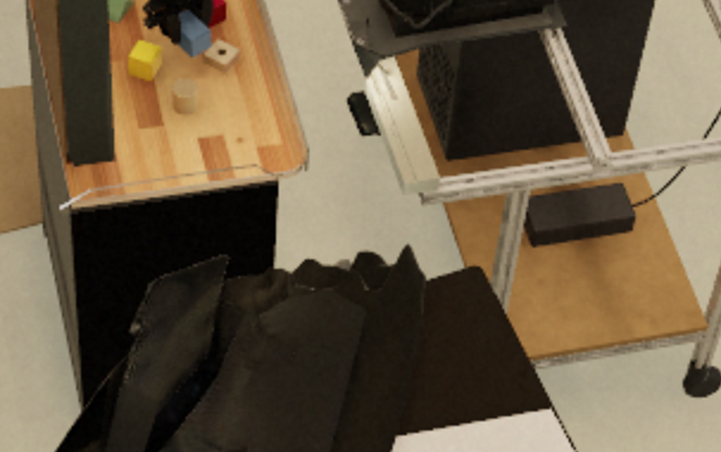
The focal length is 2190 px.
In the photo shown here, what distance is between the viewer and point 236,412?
2180 millimetres

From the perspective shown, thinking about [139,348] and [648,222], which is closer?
[139,348]

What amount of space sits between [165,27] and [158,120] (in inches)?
4.03

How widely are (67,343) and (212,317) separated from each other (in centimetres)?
63.0

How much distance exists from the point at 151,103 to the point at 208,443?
1.458 feet

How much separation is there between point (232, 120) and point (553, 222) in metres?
0.543

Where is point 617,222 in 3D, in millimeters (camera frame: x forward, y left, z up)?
(2799, -329, 5)

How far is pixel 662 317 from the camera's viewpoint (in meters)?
2.745

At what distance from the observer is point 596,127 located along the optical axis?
2.438 meters

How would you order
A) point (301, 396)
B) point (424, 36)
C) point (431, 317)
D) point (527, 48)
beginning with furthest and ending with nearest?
1. point (527, 48)
2. point (424, 36)
3. point (431, 317)
4. point (301, 396)

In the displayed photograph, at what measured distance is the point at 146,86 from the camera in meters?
2.441

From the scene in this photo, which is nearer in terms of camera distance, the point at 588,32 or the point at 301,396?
the point at 301,396

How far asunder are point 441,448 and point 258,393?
0.643 feet

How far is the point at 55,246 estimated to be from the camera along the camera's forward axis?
276.0cm

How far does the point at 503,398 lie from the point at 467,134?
64.3cm

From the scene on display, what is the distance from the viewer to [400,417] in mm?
2245

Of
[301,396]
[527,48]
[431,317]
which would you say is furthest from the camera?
[527,48]

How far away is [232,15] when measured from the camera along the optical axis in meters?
2.517

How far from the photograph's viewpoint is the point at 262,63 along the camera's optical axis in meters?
2.474

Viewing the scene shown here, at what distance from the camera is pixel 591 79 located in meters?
2.817

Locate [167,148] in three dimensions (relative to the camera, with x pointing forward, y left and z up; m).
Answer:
(2.387, 0.208, 0.084)

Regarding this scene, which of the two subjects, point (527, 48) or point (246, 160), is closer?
point (246, 160)

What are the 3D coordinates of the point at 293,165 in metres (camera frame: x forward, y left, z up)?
(2.383, 0.072, 0.066)
